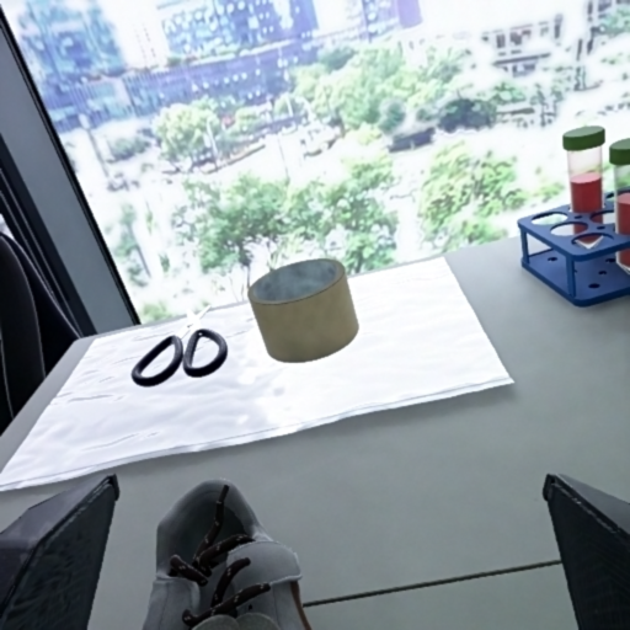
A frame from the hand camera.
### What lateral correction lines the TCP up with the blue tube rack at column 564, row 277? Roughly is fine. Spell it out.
twenty-one centimetres right

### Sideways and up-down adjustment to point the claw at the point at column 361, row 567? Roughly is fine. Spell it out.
two centimetres right and seventeen centimetres down

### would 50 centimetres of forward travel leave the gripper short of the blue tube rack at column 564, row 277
no

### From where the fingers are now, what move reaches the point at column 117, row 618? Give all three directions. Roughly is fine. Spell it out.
eleven centimetres left, twenty centimetres down and twelve centimetres forward

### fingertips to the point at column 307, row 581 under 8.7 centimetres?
no

